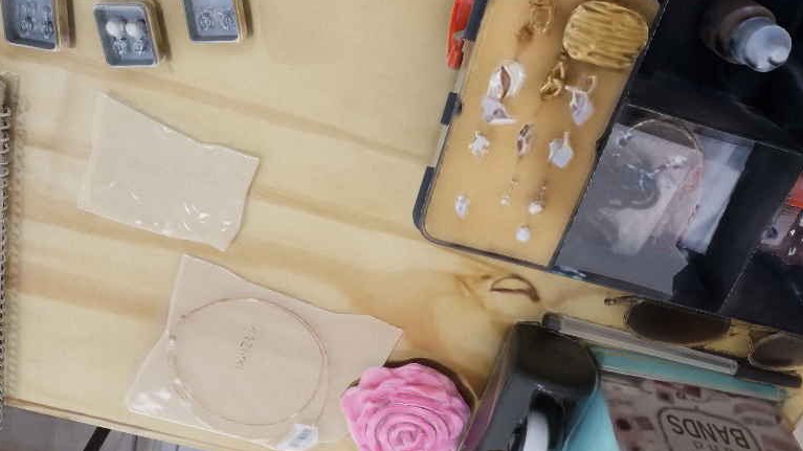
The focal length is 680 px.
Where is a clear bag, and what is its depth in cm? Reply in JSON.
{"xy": [209, 359], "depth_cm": 34.4}
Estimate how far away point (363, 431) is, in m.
0.35
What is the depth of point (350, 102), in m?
0.28
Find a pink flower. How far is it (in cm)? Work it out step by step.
Location: (377, 409)
Edge pixels: (345, 417), (469, 417)
Size in the image = 469 - 345 = 124 px
Physical size ≈ 6.4 cm
Depth = focal length · physical size / size in the image = 680 · 6.4 / 124 = 35.1 cm
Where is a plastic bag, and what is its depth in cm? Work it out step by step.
Location: (132, 156)
Edge pixels: (92, 151), (244, 201)
Size in the image = √((244 - 92)² + (201 - 151)²) = 160 px
Physical size ≈ 6.6 cm
Depth = focal length · physical size / size in the image = 680 · 6.6 / 160 = 28.1 cm
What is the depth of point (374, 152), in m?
0.29
